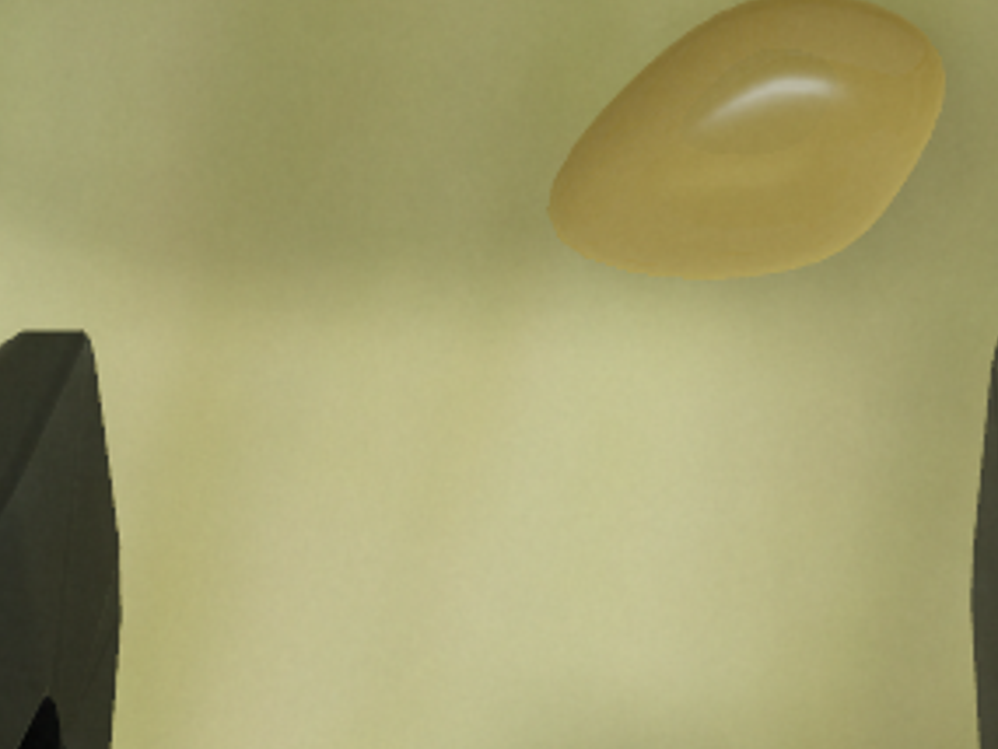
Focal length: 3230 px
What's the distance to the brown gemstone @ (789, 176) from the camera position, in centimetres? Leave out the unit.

16.1

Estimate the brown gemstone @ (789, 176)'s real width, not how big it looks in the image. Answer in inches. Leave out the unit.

0.8

